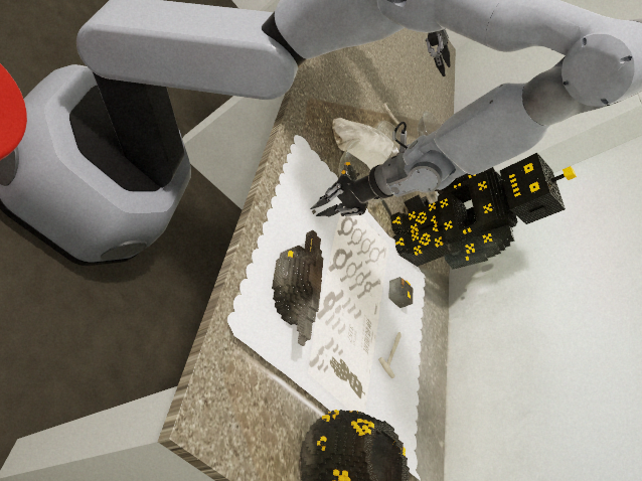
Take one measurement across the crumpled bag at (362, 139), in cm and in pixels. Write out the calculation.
True span ≈ 17.2 cm
Edges: (333, 131), (392, 148)
Apparent span = sqrt((392 - 333)^2 + (148 - 131)^2) = 61 px
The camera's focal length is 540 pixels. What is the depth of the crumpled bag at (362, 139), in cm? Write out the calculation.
Depth = focal length * true span / apparent span = 540 * 17.2 / 61 = 152.3 cm
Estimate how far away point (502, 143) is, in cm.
81.3
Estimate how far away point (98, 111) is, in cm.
148.7
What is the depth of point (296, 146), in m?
1.26
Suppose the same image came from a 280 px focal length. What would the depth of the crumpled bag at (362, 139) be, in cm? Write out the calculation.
Depth = focal length * true span / apparent span = 280 * 17.2 / 61 = 79.0 cm
